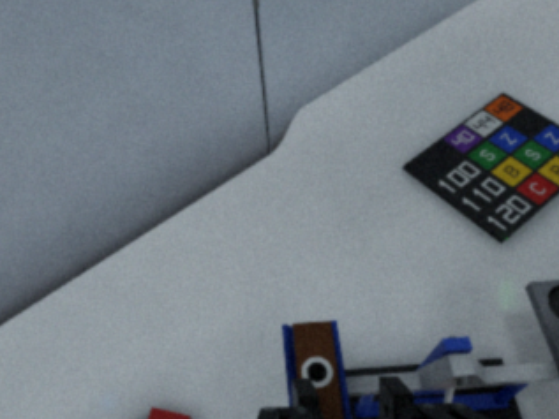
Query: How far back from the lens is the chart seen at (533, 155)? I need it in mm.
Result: approx. 401 millimeters
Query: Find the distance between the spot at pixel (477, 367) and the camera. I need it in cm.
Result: approx. 24.0 centimeters
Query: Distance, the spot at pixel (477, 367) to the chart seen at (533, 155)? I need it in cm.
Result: approx. 22.2 centimeters
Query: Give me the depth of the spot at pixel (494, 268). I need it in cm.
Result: approx. 35.3 centimeters
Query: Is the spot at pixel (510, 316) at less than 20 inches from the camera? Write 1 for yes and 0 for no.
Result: 1
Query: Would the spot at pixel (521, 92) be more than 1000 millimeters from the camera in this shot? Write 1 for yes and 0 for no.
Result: 0
